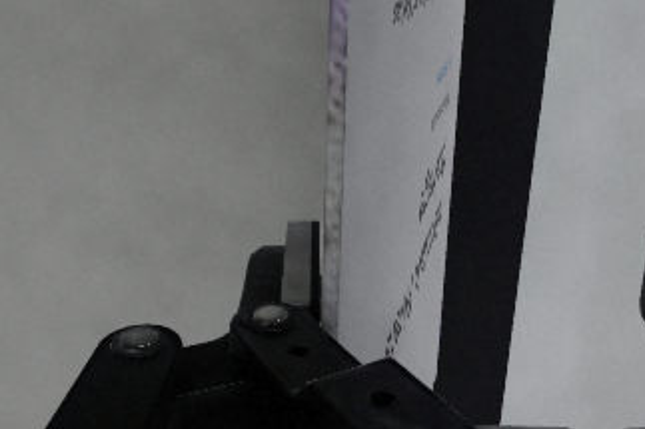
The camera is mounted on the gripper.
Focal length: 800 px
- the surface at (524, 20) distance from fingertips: 0.233 meters
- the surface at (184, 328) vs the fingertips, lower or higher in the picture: lower
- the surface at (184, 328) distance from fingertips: 0.146 meters
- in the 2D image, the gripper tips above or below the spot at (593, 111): below
